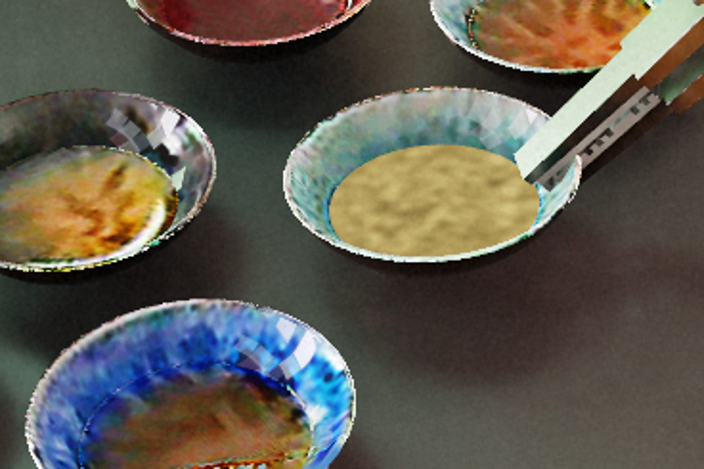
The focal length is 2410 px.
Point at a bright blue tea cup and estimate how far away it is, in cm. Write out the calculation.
Position in the image: (276, 406)
Edges: (26, 418), (353, 418)
Span in pixels = 353 - 26 = 327 px
Real span ≈ 8.5 cm
Distance = focal length · real span / span in pixels = 2410 · 8.5 / 327 = 62.6 cm
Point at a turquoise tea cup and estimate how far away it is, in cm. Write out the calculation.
Position in the image: (462, 188)
Edges: (283, 183), (577, 183)
Span in pixels = 577 - 283 = 294 px
Real span ≈ 8.4 cm
Distance = focal length · real span / span in pixels = 2410 · 8.4 / 294 = 68.9 cm
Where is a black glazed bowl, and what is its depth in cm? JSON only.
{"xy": [50, 211], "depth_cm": 70.4}
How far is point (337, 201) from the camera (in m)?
0.699
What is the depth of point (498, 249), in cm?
65.8
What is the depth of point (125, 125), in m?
0.727
